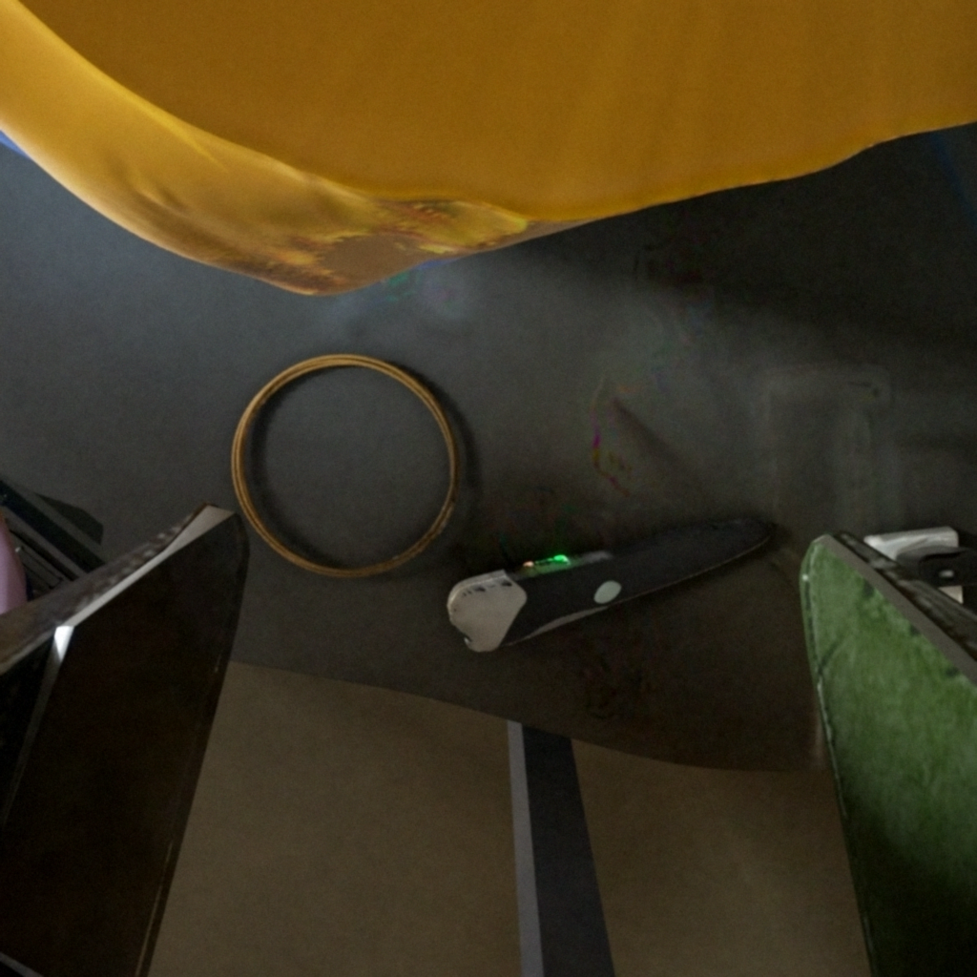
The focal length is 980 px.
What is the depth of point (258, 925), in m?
1.150
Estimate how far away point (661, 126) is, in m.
0.190
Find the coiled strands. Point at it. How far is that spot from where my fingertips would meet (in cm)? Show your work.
Where the fingertips would meet: at (518, 513), depth: about 14.4 cm
Coiled strands: at (275, 384), depth: about 52.0 cm
Forward = object depth - fingertip depth = 52.0 - 14.4 = 37.6 cm
Right of the fingertips: about -11.8 cm
Down from the fingertips: about -5.9 cm
Total distance = sqrt(forward^2 + right^2 + down^2) = sqrt(37.6^2 + (-11.8)^2 + (-5.9)^2) = 39.8 cm
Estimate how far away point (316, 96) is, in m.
0.168
